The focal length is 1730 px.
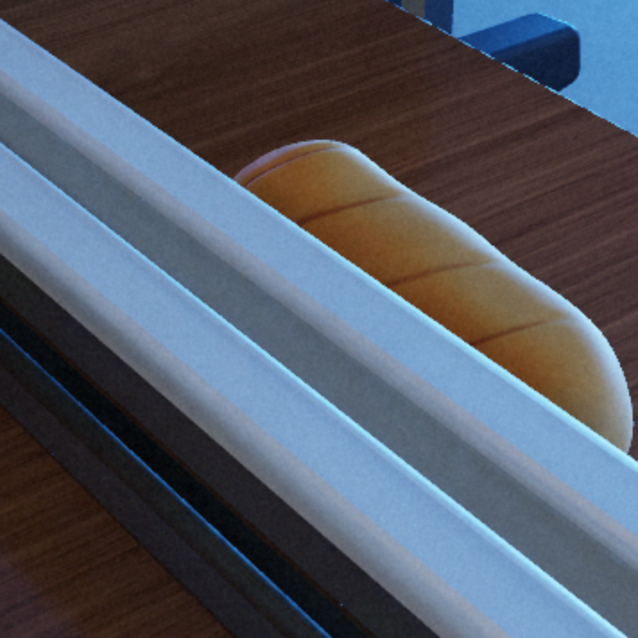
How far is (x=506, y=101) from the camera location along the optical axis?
1.255ft

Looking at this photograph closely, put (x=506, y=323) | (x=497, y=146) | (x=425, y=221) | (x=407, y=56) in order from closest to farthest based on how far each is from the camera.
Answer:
1. (x=506, y=323)
2. (x=425, y=221)
3. (x=497, y=146)
4. (x=407, y=56)

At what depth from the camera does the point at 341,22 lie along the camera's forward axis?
1.365 feet

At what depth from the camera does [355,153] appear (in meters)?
0.303

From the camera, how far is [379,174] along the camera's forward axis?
298 millimetres

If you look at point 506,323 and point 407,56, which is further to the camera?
point 407,56

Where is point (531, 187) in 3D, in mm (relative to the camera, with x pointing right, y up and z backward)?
(43, 27, -352)

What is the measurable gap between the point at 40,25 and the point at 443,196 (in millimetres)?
121

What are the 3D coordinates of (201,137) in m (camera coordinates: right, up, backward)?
(-0.025, 0.039, -0.369)

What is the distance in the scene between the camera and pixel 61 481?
277 mm

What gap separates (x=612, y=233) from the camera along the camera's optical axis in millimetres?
337

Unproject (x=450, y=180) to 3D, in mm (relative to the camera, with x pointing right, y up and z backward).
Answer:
(27, 28, -354)

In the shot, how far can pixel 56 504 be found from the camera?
272 mm

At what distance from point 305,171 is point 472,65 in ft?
0.361

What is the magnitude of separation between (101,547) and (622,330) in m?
0.104

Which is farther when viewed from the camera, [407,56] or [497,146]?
[407,56]

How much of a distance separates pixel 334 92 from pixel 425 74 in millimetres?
23

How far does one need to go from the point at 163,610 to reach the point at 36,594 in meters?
0.019

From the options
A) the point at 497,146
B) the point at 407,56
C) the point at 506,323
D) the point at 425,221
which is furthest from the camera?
the point at 407,56

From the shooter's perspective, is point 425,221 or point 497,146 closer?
point 425,221

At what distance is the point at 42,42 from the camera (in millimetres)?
407

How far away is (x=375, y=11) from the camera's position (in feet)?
1.381
